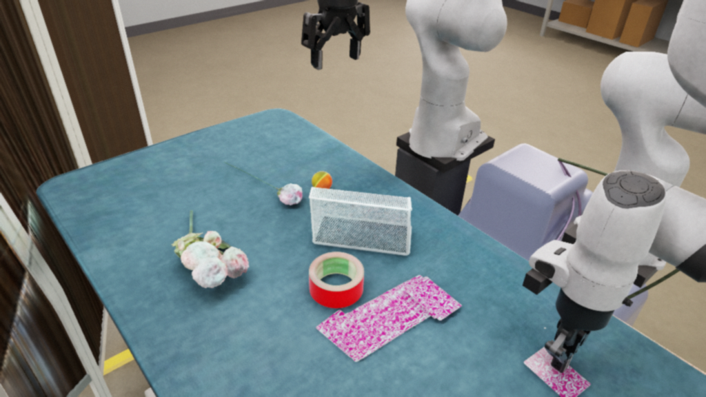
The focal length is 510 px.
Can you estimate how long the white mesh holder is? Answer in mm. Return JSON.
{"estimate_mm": 197}
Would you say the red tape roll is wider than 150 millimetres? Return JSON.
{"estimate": false}
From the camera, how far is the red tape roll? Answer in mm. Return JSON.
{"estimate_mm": 947}
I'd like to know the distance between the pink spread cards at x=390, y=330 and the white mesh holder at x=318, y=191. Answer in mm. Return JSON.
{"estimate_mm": 308}
